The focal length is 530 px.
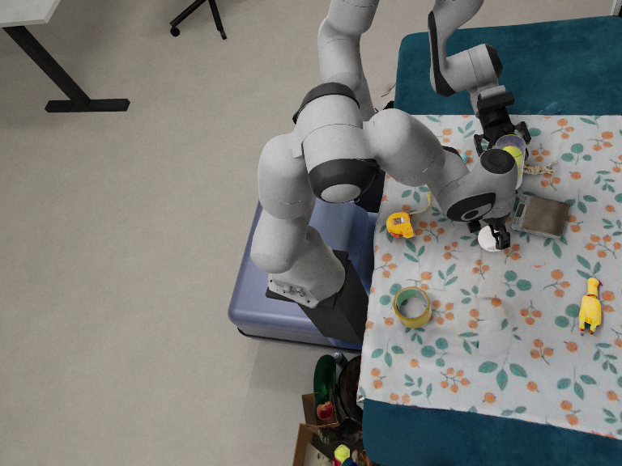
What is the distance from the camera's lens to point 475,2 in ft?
3.946

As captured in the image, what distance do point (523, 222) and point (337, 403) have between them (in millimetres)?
870

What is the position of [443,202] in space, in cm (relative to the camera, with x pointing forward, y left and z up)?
(115.9, -29.0, 6.6)

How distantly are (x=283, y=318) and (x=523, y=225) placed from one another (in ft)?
2.934

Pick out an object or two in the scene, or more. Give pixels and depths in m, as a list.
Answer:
- yellow tape measure (398,229): 1.473 m
- kitchen scale (532,212): 1.408 m
- yellow packing tape roll (411,322): 1.326 m
- yellow rubber chicken (594,315): 1.236 m

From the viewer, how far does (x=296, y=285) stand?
141.7cm

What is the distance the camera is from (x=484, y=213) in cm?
116.3

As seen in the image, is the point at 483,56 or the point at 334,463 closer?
the point at 483,56

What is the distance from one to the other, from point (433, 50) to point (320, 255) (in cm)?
58.9

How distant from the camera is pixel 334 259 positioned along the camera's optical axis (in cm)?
142.4

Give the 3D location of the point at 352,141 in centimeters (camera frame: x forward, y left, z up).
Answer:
(87.0, -6.9, 15.0)

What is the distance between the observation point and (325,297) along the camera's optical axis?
144.6 centimetres

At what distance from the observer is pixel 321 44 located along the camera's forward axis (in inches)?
54.56

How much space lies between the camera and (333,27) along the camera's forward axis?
129.4 cm

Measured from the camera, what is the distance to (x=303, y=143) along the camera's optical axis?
36.09 inches

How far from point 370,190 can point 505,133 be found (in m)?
0.547

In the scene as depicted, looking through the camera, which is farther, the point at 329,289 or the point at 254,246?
the point at 329,289

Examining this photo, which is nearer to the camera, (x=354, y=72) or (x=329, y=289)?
(x=354, y=72)
